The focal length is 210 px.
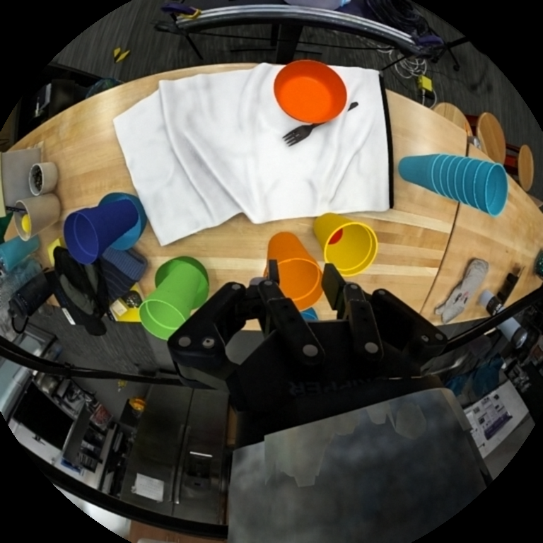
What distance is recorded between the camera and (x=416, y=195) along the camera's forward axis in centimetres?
37.0

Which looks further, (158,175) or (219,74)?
(158,175)

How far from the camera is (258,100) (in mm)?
276

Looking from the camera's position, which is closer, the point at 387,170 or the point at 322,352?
the point at 322,352

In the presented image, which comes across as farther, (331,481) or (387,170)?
(387,170)

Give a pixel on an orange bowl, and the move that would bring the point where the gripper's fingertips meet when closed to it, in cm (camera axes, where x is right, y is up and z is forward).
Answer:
[307,85], offset (4.0, 32.5, 9.4)

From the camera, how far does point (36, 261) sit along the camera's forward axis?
0.368m

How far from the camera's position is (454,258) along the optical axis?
452mm

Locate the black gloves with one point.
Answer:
(90, 281)

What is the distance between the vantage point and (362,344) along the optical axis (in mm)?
74

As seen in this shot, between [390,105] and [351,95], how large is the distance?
9.4cm

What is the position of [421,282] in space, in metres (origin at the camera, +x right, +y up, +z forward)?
(0.416, -0.031, 0.483)

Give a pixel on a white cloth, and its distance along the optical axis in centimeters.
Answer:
[237,121], 29.5 centimeters

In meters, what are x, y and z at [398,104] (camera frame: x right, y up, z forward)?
(0.258, 0.338, 0.276)

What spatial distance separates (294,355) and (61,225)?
0.656 m

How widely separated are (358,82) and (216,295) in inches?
17.18

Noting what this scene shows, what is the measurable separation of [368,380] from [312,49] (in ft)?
5.470

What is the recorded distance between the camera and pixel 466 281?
1.578 feet

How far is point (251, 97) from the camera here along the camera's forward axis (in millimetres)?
267

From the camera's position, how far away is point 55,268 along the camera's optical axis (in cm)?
31.8
